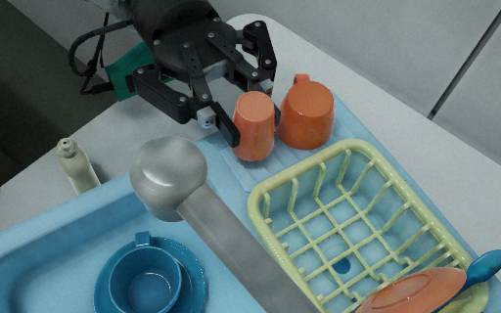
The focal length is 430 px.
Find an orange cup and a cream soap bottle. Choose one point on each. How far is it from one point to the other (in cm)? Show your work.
Orange cup: at (304, 112), depth ≈ 37.3 cm
Cream soap bottle: at (74, 168), depth ≈ 40.9 cm
Difference in the image plane ≈ 22.2 cm
Depth difference = 40.9 - 37.3 = 3.6 cm
Straight-line distance = √(difference in the image plane² + depth difference²) = √(22.2² + 3.6²) = 22.5 cm
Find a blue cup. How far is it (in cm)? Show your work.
Pixel: (151, 291)
Edges: (118, 260), (176, 299)
Size in the image = √((176 - 118)² + (299 - 260)²) = 70 px
True size ≈ 5.9 cm
Distance = focal length · true size / size in the image = 430 · 5.9 / 70 = 36.2 cm
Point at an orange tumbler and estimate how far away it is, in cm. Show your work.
Pixel: (249, 109)
Edges: (236, 126), (273, 126)
Size in the image = 273 - 236 = 37 px
True size ≈ 3.1 cm
Distance = focal length · true size / size in the image = 430 · 3.1 / 37 = 36.0 cm
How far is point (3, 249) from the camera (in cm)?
34.0
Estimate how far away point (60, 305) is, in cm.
37.6
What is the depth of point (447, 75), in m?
0.504
